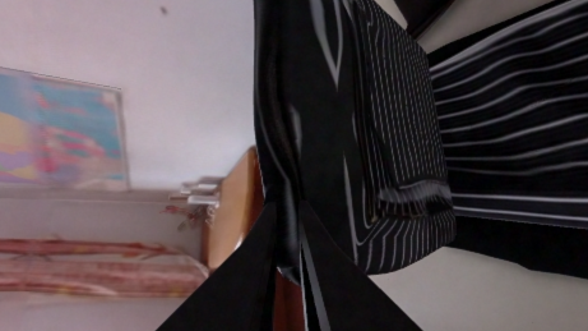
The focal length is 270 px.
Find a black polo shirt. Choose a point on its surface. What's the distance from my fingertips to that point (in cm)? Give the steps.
Where the fingertips would meet: at (288, 212), depth: about 10.8 cm
Black polo shirt: at (583, 252), depth: about 20.6 cm
Forward = object depth - fingertip depth = 20.6 - 10.8 = 9.8 cm
Right of the fingertips: about 23.5 cm
Down from the fingertips: about 6.0 cm
Distance = sqrt(forward^2 + right^2 + down^2) = sqrt(9.8^2 + 23.5^2 + 6.0^2) = 26.2 cm
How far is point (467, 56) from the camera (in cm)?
27.7
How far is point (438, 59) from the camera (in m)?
0.335
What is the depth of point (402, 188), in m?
0.164
